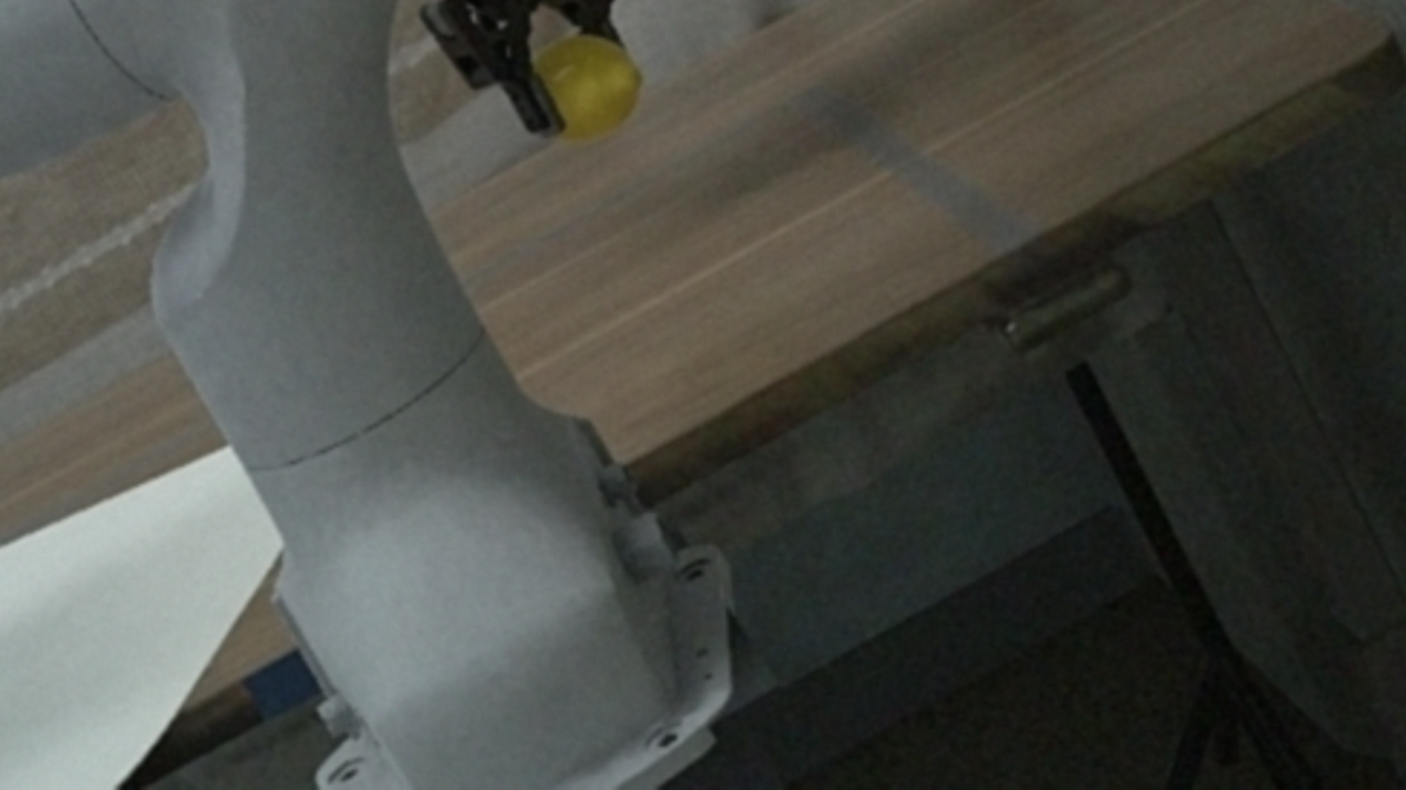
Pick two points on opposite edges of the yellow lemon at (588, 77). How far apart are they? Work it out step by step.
Real size ≈ 6.0 cm
Edges: (577, 35), (604, 135)
Size in the image = sqrt((604 - 577)^2 + (135 - 35)^2) = 104 px
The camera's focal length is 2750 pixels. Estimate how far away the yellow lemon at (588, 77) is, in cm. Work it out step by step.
Distance from the camera = focal length * real size / size in the image = 2750 * 6.0 / 104 = 158.7 cm
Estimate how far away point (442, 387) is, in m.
1.051
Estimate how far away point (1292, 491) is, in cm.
176.7
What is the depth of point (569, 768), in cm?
99.0
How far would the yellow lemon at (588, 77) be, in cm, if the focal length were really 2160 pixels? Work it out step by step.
Distance from the camera = focal length * real size / size in the image = 2160 * 6.0 / 104 = 124.6 cm
